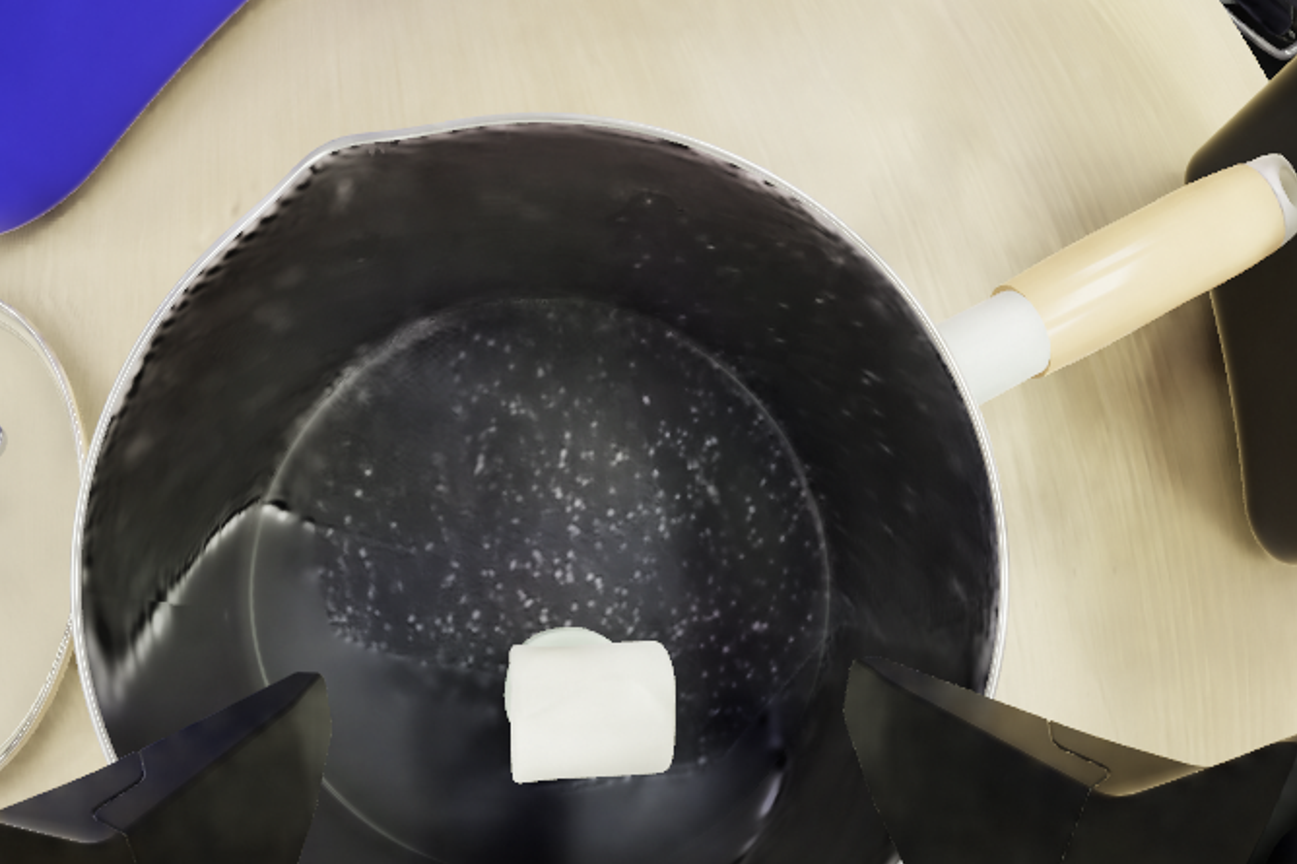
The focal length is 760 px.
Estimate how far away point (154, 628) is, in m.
0.140
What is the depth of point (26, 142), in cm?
17.3
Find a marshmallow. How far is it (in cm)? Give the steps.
Location: (579, 694)
Opposite edges: (510, 713), (675, 708)
Span in the image = √((675 − 510)² + (713 − 708)²) = 165 px
Real span ≈ 3.0 cm
Distance from the camera = focal length × real span / span in the image = 760 × 3.0 / 165 = 13.8 cm
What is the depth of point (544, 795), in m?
0.182
